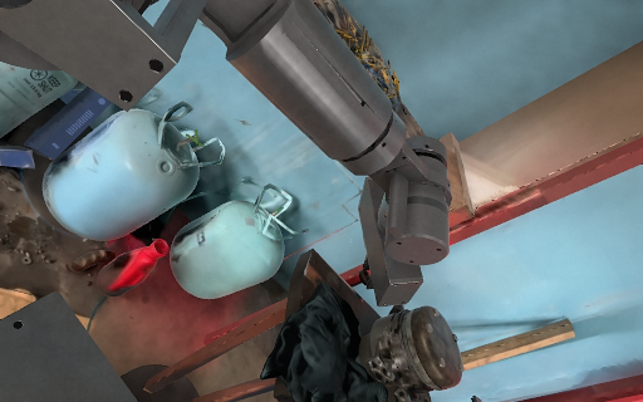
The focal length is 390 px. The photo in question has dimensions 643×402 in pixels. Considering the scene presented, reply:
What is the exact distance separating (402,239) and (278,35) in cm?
19.4

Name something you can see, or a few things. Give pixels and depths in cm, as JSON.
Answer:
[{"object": "dark cloth", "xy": [335, 373], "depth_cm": 53.8}, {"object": "blue gas cylinder", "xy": [138, 158], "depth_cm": 85.0}, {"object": "round metal cover", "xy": [437, 353], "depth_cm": 56.3}, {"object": "red bottle", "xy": [131, 271], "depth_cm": 92.6}, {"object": "wooden batten", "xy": [559, 334], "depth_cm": 121.9}, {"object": "teal gas cylinder", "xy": [207, 251], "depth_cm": 100.3}]

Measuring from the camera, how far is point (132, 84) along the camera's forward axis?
14.8cm

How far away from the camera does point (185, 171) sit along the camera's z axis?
92.8cm

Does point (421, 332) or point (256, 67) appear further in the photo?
point (421, 332)

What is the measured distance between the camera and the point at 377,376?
568 millimetres

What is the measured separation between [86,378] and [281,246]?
63.0 cm

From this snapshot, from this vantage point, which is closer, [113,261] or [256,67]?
[256,67]

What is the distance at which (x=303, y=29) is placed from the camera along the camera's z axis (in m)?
0.25

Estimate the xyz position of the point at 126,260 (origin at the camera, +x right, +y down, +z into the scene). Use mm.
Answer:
(-460, 140, 929)

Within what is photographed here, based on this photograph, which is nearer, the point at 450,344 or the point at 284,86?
the point at 284,86

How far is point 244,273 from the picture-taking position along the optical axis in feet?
3.31

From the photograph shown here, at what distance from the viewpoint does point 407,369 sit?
0.57m

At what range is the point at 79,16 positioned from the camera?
0.13m

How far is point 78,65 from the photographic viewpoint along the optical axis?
0.14 meters

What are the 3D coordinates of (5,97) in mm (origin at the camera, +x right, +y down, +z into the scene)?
(-626, -205, 782)

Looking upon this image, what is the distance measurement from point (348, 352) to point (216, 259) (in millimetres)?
513

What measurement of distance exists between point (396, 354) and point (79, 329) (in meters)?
0.44
